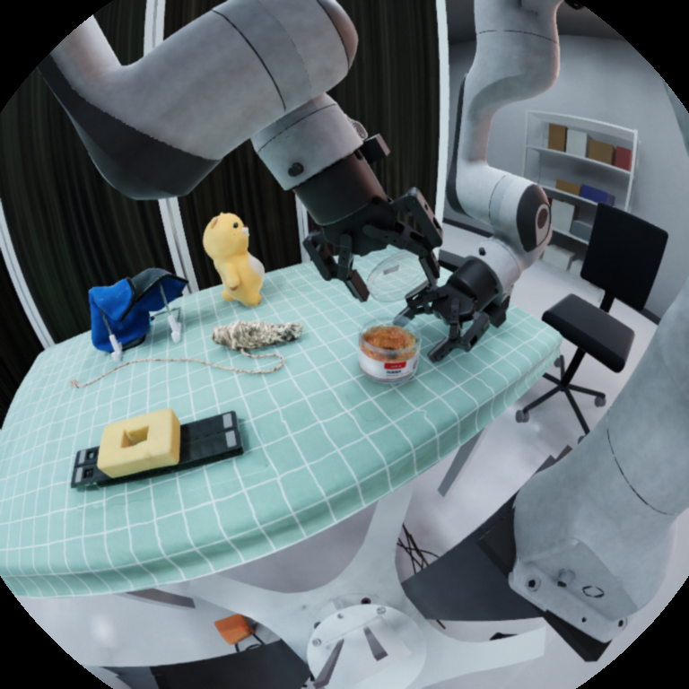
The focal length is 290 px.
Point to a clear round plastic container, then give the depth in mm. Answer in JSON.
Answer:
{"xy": [400, 342], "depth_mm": 398}

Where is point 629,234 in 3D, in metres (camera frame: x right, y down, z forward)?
(1.299, -0.501, 0.768)

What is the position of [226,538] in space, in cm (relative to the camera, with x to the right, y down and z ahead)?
(-12.0, 19.7, 22.7)

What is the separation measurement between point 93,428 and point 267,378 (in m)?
0.307

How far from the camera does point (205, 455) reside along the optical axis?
0.920ft

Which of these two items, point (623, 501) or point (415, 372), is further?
point (415, 372)

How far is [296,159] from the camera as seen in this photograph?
0.196m

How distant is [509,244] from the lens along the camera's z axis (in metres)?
0.377

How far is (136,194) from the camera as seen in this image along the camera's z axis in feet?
0.400

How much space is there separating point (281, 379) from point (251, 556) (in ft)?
0.799

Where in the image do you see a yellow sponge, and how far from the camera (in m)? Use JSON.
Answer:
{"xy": [157, 439], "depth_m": 0.260}

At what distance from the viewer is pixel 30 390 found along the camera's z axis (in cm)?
35.5

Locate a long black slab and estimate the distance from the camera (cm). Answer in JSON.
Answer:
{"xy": [213, 441], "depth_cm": 29.6}

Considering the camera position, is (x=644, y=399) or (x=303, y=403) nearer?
(x=644, y=399)

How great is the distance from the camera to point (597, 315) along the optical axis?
97.8cm

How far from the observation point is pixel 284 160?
0.651 ft

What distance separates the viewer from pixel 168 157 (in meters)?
0.108

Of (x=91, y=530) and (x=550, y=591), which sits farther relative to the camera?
(x=91, y=530)

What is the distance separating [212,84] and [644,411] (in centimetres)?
28.8

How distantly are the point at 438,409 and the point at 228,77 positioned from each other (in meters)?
0.380
